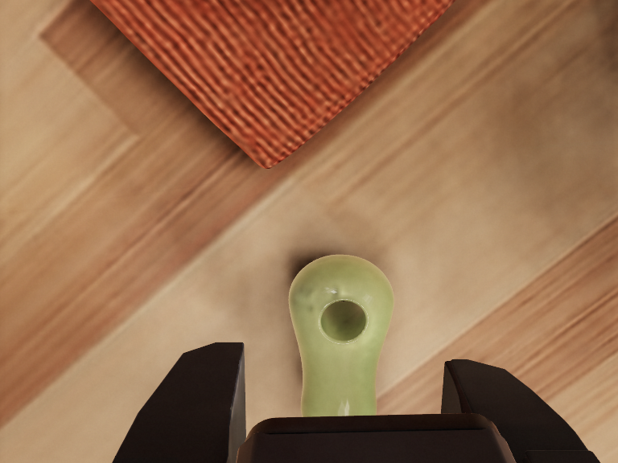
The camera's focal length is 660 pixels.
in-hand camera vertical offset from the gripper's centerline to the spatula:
Up 5 mm
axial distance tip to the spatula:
9 mm
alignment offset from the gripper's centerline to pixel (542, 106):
Right 46 mm, up 60 mm
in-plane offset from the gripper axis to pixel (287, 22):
Left 11 mm, up 78 mm
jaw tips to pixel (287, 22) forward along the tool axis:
16 mm
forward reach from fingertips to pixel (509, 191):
28 mm
